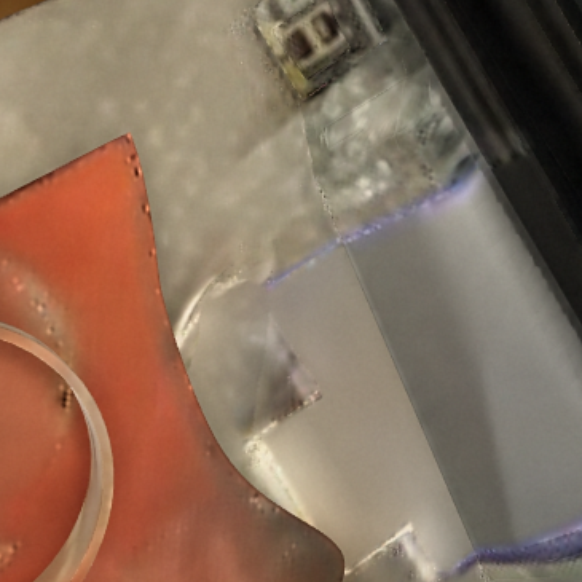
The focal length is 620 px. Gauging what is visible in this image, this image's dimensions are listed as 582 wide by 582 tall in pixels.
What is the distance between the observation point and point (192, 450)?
22.8cm

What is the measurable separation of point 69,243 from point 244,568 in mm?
136

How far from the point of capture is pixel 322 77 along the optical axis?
0.249 metres

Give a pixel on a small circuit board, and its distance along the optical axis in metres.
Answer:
[314,15], 0.236 metres

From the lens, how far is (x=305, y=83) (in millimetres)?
250

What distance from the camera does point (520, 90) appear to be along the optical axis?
20.6 cm

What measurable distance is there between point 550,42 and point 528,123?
3.1cm

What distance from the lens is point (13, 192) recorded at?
0.203 m

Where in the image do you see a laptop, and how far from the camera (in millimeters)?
[550, 13], 187 millimeters

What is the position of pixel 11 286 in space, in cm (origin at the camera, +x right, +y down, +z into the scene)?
(-9.4, -0.2, 20.2)

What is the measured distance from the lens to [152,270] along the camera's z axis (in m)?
0.223

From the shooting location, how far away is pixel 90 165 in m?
0.214

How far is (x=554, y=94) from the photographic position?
19.9cm

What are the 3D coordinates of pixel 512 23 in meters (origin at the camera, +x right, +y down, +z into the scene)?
(0.068, -0.083, 0.192)

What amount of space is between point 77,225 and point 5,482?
0.088 metres
